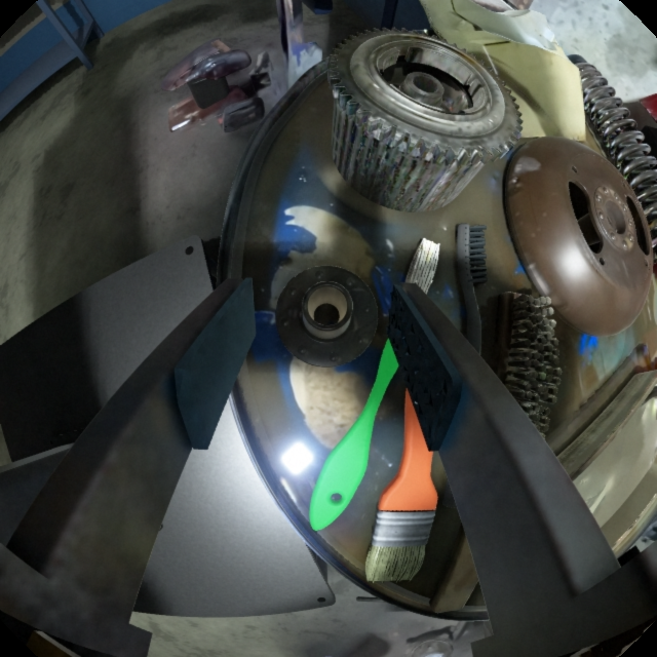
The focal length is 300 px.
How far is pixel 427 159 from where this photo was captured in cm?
11.3

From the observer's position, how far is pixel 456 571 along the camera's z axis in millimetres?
141

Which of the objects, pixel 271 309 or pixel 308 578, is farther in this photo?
pixel 308 578

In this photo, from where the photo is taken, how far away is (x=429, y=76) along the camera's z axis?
0.412 ft

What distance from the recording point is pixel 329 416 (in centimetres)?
16.0

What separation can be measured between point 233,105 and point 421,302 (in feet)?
2.758

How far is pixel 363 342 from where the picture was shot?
0.160 m

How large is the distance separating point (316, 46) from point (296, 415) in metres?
0.565

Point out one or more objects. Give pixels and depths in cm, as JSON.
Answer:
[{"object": "small gray brush", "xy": [465, 260], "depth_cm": 16.0}, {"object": "small flanged hub", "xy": [343, 288], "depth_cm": 12.6}, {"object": "brown drum", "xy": [615, 291], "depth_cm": 13.0}, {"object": "orange paint brush", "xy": [403, 528], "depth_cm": 14.5}, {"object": "wooden handled wire brush", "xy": [511, 364], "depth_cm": 14.4}]

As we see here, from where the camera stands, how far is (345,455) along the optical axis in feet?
0.498

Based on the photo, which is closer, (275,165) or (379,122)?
(379,122)

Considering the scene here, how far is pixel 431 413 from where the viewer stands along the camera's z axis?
2.18 inches

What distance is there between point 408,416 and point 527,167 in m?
0.176

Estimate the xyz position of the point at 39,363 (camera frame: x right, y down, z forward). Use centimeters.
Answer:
(-48.0, 5.9, 33.7)

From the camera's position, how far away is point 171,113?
632 millimetres

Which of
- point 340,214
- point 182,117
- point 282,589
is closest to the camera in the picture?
point 340,214

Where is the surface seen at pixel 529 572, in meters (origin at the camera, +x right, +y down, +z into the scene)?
(0.023, 0.028, 0.021)

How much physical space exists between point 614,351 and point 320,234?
9.66 inches
